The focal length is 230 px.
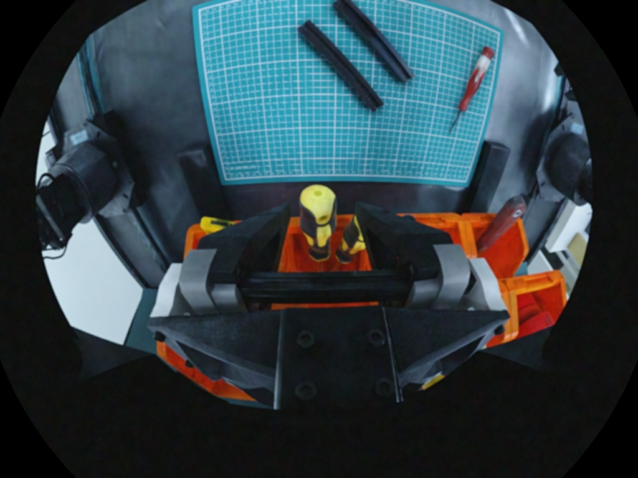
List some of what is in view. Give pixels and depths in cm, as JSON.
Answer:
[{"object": "black stand", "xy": [200, 157], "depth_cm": 31.1}]

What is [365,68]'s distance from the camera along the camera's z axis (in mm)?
251

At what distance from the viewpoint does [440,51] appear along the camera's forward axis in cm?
22.1

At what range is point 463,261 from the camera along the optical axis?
8.3cm

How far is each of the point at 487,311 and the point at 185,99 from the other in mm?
406

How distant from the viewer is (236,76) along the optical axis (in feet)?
0.83

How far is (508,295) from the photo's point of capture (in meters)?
0.16

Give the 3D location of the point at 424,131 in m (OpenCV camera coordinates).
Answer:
(0.162, -0.166, 0.310)

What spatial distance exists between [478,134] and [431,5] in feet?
0.72

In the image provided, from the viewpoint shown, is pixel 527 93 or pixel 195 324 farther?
pixel 527 93

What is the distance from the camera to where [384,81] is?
10.32 inches

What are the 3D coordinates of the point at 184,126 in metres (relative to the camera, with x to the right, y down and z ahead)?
(-0.212, -0.177, 0.298)

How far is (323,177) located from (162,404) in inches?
14.81

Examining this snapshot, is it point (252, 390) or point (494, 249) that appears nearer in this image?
point (252, 390)

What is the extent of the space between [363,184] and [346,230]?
0.649 feet

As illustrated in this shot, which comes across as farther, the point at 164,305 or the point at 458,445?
the point at 164,305

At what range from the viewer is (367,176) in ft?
1.21

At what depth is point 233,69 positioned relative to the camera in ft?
0.80
